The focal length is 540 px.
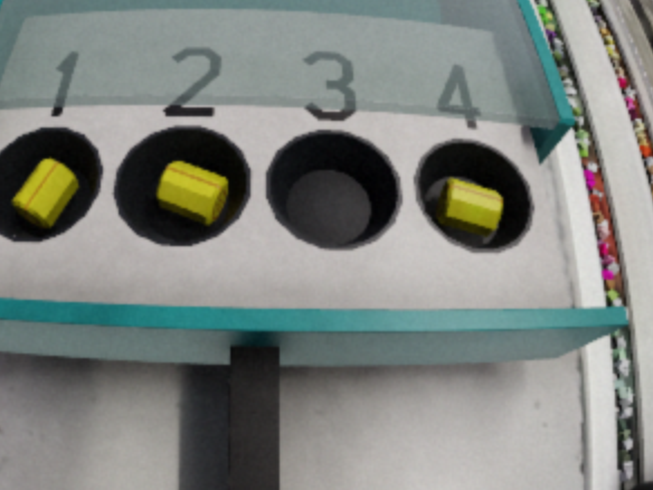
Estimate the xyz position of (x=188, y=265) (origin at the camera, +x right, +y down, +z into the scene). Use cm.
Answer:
(-2.6, 0.4, 10.1)

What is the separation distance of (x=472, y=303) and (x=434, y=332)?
20 millimetres

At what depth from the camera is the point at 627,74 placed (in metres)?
0.194

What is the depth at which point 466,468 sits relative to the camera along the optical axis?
0.120m

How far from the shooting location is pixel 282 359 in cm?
10.7

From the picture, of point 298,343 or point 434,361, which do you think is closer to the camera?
point 298,343

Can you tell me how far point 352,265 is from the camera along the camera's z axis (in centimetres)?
10.6

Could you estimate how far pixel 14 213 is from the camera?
0.358 ft

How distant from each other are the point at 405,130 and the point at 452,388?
63 mm

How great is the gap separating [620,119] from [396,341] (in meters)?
0.144

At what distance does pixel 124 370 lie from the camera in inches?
4.65

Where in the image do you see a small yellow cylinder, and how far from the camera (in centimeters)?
(200, 198), 10.7 centimeters

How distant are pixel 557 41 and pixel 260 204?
0.154 m

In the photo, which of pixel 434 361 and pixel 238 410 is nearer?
pixel 238 410

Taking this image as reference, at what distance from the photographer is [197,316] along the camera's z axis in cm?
8.5

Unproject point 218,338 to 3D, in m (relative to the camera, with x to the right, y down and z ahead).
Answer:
(-0.019, 0.016, 0.091)

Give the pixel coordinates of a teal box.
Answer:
(349, 128)

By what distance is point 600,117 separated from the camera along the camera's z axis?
17.7 cm
